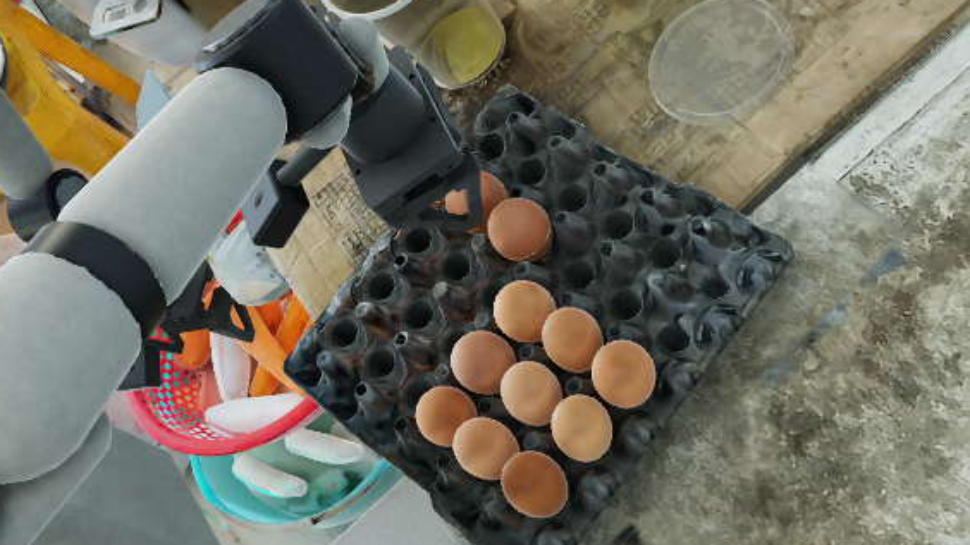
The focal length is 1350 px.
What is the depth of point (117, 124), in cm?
240.1
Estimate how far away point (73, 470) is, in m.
0.548
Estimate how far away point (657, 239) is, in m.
0.925
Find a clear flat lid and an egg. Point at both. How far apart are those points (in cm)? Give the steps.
Clear flat lid: at (718, 42), depth ≈ 102.0 cm
Egg: at (566, 330), depth ≈ 86.6 cm
Difference across the image ≈ 23.8 cm
Depth difference = 102.0 − 86.6 = 15.4 cm
Straight-line distance = √(difference across the image² + depth difference²) = √(23.8² + 15.4²) = 28.3 cm
